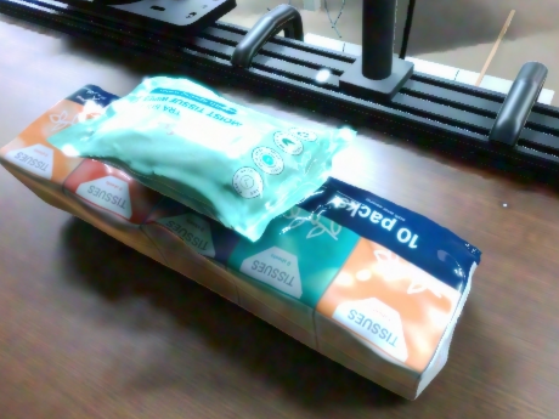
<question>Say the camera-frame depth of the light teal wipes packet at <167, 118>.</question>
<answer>20.8 cm</answer>
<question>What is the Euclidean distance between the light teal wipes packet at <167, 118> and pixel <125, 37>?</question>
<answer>27.3 cm</answer>
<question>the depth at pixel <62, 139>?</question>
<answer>21.9 cm</answer>
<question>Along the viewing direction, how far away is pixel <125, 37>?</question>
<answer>43.8 cm</answer>
